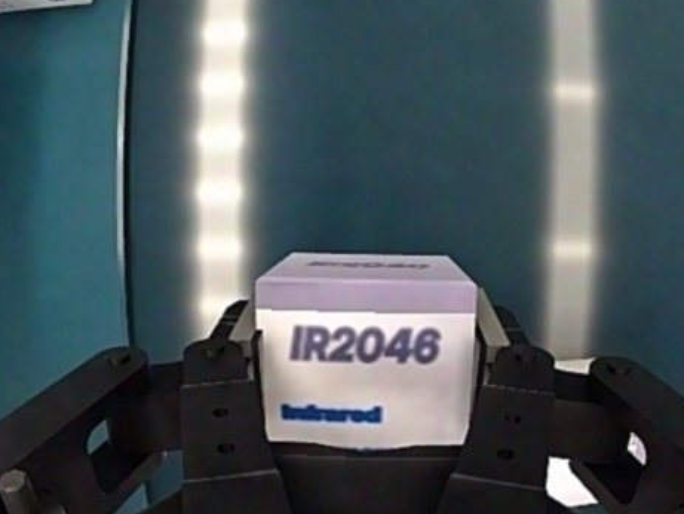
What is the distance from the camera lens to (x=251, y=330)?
0.123 meters

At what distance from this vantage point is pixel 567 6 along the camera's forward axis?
224 millimetres

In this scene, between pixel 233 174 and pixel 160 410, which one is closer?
pixel 160 410

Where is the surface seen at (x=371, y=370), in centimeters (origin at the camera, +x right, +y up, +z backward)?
(0.6, -2.5, -12.3)

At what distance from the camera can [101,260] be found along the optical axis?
0.788 feet

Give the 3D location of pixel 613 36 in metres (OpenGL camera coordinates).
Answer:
(0.121, 0.099, -0.224)

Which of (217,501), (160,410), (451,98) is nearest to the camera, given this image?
(217,501)

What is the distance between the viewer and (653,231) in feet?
0.767

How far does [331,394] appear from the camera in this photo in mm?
124

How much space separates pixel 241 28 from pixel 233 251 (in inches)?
3.82

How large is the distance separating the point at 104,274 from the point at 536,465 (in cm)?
21.7

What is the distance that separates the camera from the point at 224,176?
242 mm

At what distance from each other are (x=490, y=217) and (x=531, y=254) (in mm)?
25

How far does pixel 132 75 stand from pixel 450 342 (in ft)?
0.639

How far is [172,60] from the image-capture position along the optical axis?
0.237 m

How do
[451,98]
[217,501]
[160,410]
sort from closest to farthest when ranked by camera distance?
1. [217,501]
2. [160,410]
3. [451,98]

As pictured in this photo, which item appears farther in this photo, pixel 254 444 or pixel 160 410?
pixel 160 410

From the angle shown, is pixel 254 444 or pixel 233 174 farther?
pixel 233 174

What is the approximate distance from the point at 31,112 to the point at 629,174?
274mm

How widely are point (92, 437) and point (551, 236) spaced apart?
232 millimetres

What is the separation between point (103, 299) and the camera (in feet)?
0.794

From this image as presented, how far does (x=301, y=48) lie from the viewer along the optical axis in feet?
0.766

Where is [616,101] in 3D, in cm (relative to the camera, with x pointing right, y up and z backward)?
(12.1, 6.9, -22.8)
